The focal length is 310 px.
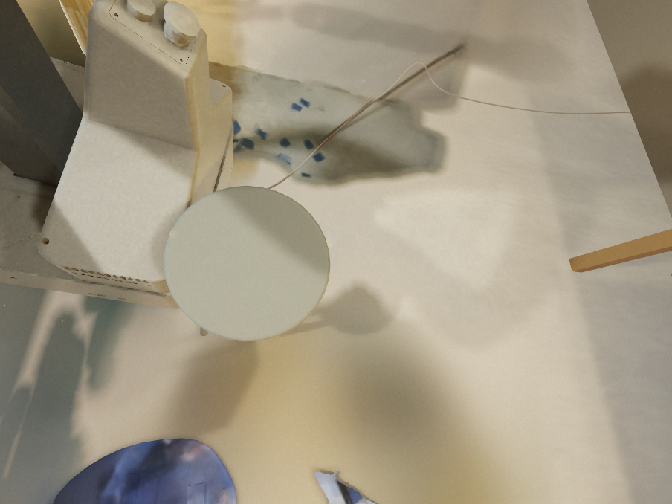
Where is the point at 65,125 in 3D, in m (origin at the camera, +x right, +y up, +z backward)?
(-0.490, 0.227, -0.529)

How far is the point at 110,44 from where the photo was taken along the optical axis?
33.1cm

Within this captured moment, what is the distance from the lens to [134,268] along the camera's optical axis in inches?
20.23

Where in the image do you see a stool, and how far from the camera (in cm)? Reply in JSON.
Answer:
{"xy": [267, 261], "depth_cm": 50.8}

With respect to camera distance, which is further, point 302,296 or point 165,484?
point 165,484

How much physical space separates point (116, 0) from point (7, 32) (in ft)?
0.667

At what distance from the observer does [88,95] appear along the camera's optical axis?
0.402 meters

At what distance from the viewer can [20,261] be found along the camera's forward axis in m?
0.551

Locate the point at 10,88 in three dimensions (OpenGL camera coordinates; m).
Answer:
(-0.454, 0.225, -0.406)

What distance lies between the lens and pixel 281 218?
541 millimetres

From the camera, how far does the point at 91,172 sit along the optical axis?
1.525 ft

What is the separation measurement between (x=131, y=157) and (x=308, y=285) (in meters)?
0.348

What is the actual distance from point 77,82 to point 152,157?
17.46 inches

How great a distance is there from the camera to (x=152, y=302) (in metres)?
0.704

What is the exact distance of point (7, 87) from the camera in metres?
0.401

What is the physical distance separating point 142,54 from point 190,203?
0.747 ft

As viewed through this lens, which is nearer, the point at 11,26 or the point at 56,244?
the point at 11,26

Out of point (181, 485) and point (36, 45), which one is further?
point (181, 485)
